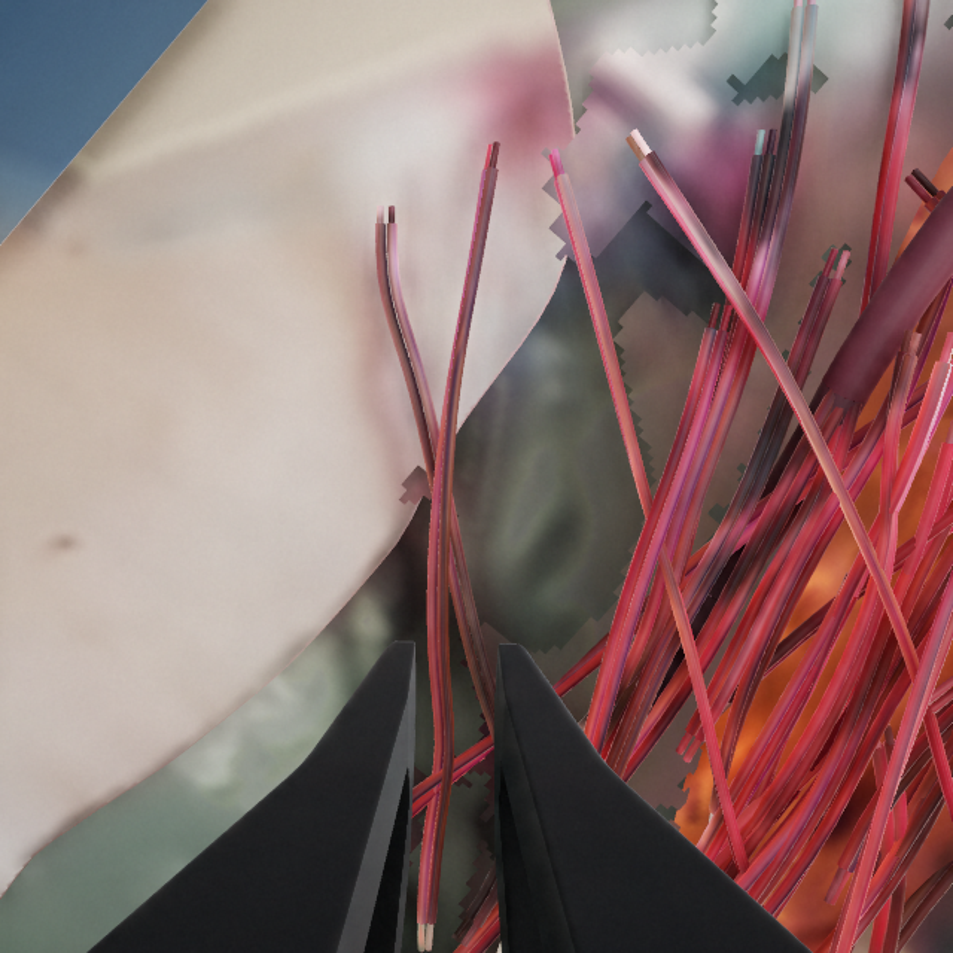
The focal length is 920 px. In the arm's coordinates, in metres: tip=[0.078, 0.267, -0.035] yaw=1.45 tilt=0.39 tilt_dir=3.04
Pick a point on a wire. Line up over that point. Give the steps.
Wire: pixel (437, 614)
Where the gripper would land: (456, 628)
Error right in the image ≈ -0.003 m
Error up in the image ≈ 0.004 m
Image right, in the arm's axes = (cos(yaw), sin(yaw)) = (cos(1.45), sin(1.45)) = (0.121, 0.993)
Image up, in the arm's axes = (-sin(yaw), cos(yaw)) = (-0.993, 0.121)
Move = error right × image right + error up × image up = -0.003 × (0.121, 0.993) + 0.004 × (-0.993, 0.121) = (-0.004, -0.002) m
Goal = tip + move = (0.078, 0.267) + (-0.004, -0.002) = (0.074, 0.265) m
Distance to move = √((-0.004)² + (-0.002)²) = 0.004 m
Lined up already (within 0.02 m)? 0.004 < 0.02, so yes
